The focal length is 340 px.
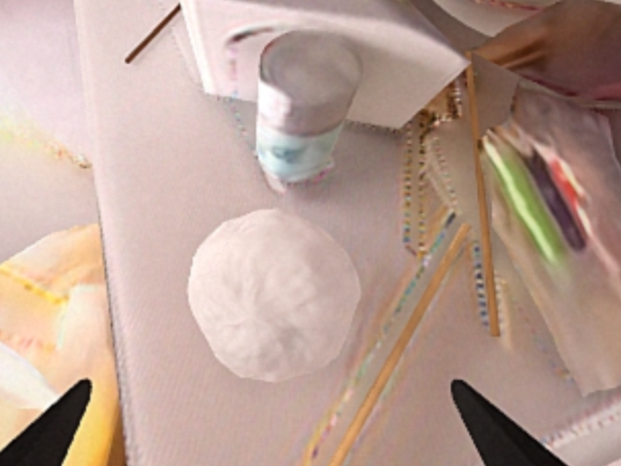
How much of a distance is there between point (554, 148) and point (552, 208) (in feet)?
0.14

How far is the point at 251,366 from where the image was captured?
0.12 metres

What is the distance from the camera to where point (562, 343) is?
181mm

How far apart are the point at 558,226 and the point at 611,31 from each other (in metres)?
0.11

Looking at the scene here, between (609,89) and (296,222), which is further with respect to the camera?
(609,89)

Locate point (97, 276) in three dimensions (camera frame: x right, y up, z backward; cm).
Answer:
(-28.7, -5.3, -40.6)

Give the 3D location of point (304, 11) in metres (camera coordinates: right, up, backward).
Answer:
(-0.006, 0.106, -0.150)

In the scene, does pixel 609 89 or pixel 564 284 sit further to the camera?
pixel 609 89

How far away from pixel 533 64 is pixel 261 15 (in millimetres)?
172

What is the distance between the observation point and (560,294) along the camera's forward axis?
7.36 inches

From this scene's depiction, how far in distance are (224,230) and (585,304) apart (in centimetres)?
17.6

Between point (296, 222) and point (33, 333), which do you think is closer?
point (296, 222)

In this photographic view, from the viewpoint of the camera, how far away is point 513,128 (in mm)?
217

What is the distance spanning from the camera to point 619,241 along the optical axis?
211mm

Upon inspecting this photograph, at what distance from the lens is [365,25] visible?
0.15 metres

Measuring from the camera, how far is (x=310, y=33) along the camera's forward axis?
0.15 metres

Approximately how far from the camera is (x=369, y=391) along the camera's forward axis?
16.7 centimetres
